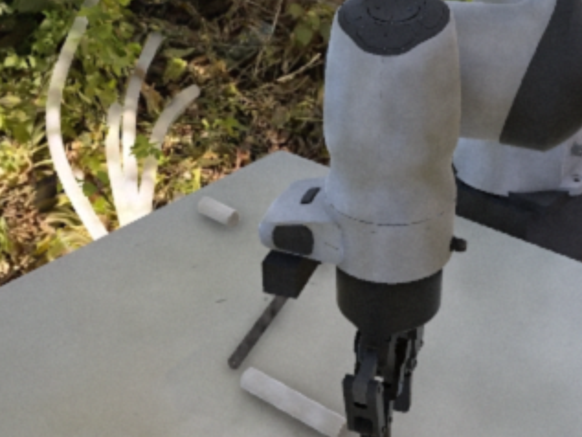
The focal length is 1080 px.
Q1. closer to camera: the spot at <360, 338> or the spot at <52, 285>?
A1. The spot at <360, 338>.

Q2. Between the spot at <342, 327> and the spot at <463, 169>, which is nearer the lens?
A2. The spot at <342, 327>.

Q3. Distance from camera to the cloth-wrapped hacksaw blade seen at <237, 353>: does it exceed 30 inches? Return a boolean.
A3. True

Q4. the spot at <353, 195> or the long white pipe seen at <333, 425> nearer to camera
A4. The spot at <353, 195>.

Q5. What distance is the spot at <514, 56> from the camera at? Say it as you would aloud.
A5. Twenty-eight inches.

Q6. Compute the norm of the vector from the cloth-wrapped hacksaw blade seen at <237, 353> to the long white pipe seen at <333, 425>. Say it as you would aloud.
A6. Five inches.

Q7. How far is the spot at <557, 202> to the spot at <353, 195>? Say it as you would aloud.
A7. Twenty-two inches.

